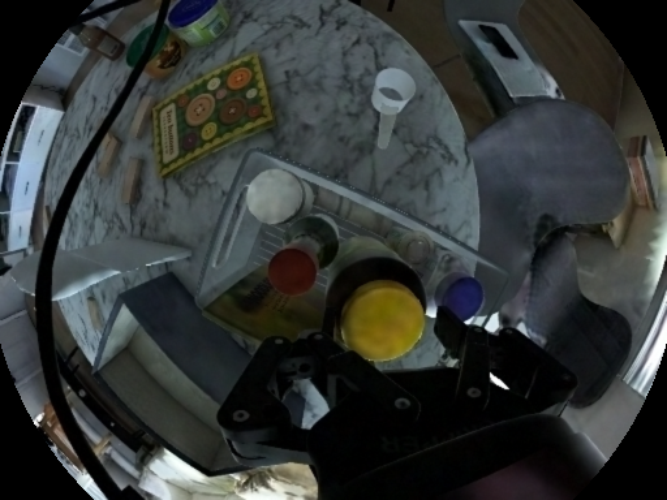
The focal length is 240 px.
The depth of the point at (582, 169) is 31 cm.
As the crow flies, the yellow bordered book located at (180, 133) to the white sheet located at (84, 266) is 23 cm.
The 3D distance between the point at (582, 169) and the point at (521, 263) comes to 36 cm.
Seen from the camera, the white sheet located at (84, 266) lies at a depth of 12 cm.
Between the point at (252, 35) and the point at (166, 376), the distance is 63 cm.
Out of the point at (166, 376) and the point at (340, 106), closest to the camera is the point at (340, 106).
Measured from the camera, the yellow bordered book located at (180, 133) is 26 cm away.
